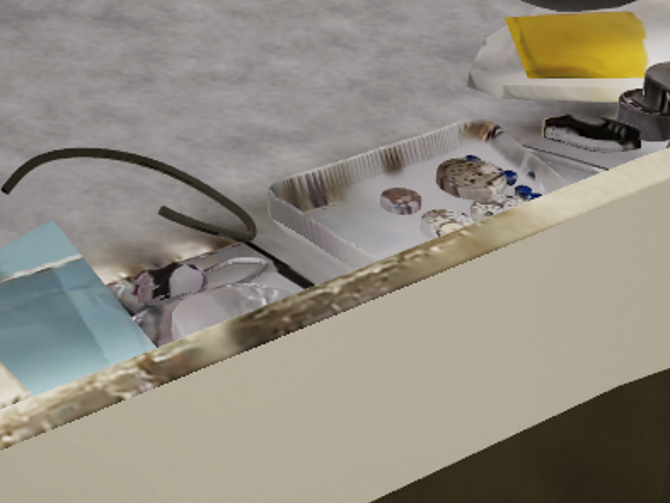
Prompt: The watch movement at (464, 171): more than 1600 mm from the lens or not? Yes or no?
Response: no

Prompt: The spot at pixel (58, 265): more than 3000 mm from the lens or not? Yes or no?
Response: no

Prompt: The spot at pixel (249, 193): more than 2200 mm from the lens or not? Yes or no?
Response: no

